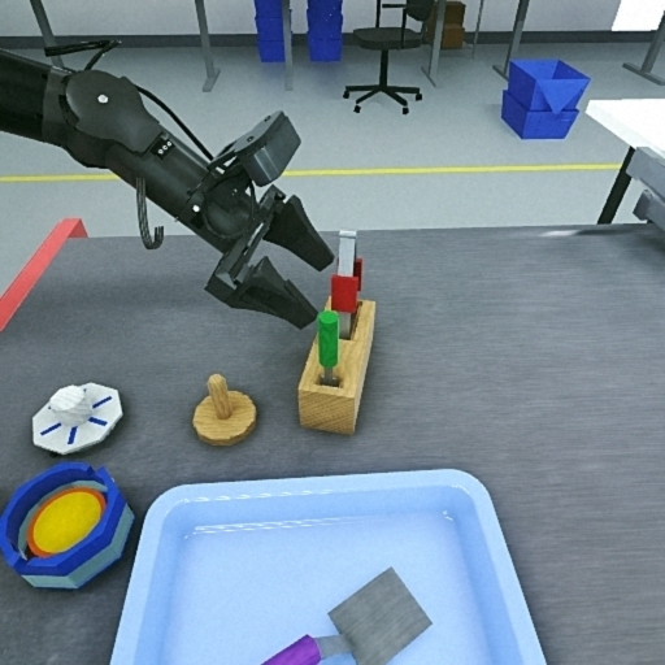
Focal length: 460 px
Prompt: Checking: how far is pixel column 633, row 277 from my camera right now?
(A) 5.4in (B) 9.0in (C) 24.8in (D) 14.9in
Response: (C) 24.8in

Prompt: Give me the range from the camera to the tub lid at pixel column 77, row 417.
(A) 16.7in (B) 37.1in (C) 24.9in
Response: (A) 16.7in

Prompt: distance pixel column 52, row 599 and the tub lid at pixel column 77, row 417
(A) 3.3in (B) 5.8in (C) 10.4in
Response: (B) 5.8in

Prompt: Using depth, how far is the green-handled utensil at pixel column 329, row 326 from the wooden peg stand at pixel column 224, row 417?
(A) 5.9in (B) 3.1in
Response: (A) 5.9in

